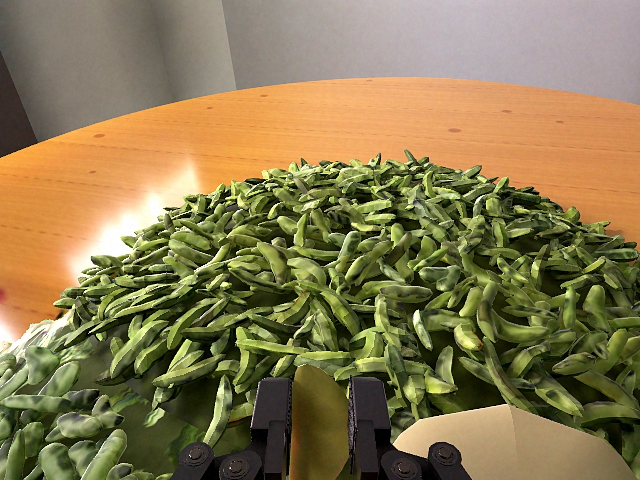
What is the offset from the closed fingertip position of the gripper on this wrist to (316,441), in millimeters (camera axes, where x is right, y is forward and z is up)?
(-1, 0, -15)

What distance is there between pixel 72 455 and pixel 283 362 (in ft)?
0.436

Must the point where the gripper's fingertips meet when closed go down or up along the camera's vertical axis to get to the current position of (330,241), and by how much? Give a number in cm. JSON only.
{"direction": "up", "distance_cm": 4.0}

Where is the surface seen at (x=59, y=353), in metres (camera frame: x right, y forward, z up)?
(-0.219, 0.430, -0.095)

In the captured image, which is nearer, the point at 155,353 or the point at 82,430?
the point at 82,430

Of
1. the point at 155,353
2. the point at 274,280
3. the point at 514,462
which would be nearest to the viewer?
the point at 514,462

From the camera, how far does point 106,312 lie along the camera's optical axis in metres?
0.435

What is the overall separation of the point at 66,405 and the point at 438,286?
268 millimetres

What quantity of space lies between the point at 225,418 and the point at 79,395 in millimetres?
94

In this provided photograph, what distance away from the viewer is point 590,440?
0.278 metres

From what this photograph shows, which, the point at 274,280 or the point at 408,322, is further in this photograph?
the point at 274,280

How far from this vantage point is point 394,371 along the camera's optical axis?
329mm

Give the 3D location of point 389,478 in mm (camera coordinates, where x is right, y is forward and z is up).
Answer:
(15, 108, -50)

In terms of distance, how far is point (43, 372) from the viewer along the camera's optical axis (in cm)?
35.6

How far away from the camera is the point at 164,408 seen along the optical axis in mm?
365

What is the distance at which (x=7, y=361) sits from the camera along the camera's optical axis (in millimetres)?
397

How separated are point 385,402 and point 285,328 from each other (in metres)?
0.241

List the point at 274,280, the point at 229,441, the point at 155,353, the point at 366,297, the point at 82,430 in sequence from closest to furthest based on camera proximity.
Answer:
the point at 82,430 → the point at 229,441 → the point at 155,353 → the point at 366,297 → the point at 274,280

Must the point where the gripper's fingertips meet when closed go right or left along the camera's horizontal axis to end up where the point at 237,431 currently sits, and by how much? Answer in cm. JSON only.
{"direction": "left", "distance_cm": 5.5}

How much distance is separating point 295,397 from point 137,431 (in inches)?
9.49

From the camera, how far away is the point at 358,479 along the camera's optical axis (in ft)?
0.374

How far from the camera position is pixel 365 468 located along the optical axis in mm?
110

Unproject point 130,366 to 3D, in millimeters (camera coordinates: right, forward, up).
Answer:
(-140, 378, -93)

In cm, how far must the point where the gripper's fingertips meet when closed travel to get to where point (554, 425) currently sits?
20.1

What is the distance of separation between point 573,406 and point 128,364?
0.987 feet

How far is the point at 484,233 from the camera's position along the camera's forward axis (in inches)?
17.67

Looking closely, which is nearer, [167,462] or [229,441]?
[167,462]
